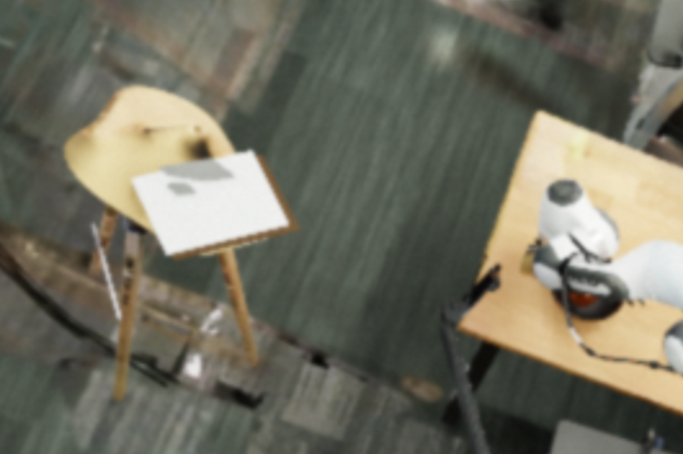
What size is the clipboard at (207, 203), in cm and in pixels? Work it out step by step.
Actual span: about 27.3 cm
Edge pixels: (149, 217), (277, 187)
Span in pixels = sqrt((277 - 149)^2 + (217 - 187)^2) = 131 px
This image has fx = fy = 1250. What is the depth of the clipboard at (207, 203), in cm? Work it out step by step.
Distance = focal length * actual span / span in pixels = 1250 * 27.3 / 131 = 260.5 cm
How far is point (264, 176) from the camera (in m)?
2.667
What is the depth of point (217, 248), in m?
2.579
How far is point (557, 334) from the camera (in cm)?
274.6
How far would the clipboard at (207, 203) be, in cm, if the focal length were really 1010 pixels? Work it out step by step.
Distance = focal length * actual span / span in pixels = 1010 * 27.3 / 131 = 210.5 cm
